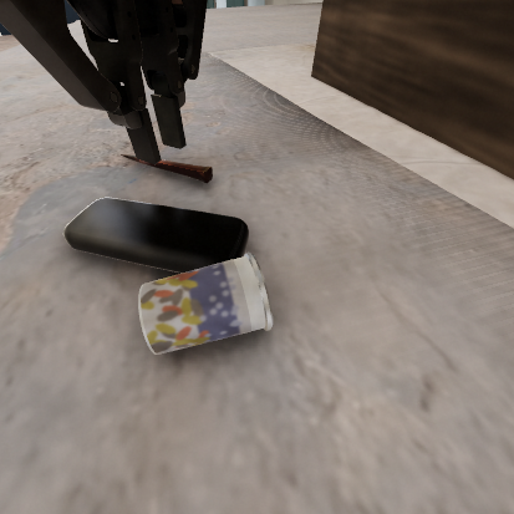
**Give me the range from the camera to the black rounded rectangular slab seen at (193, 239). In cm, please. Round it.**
14

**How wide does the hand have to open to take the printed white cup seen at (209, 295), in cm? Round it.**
3

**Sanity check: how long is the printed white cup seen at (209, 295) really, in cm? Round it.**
5

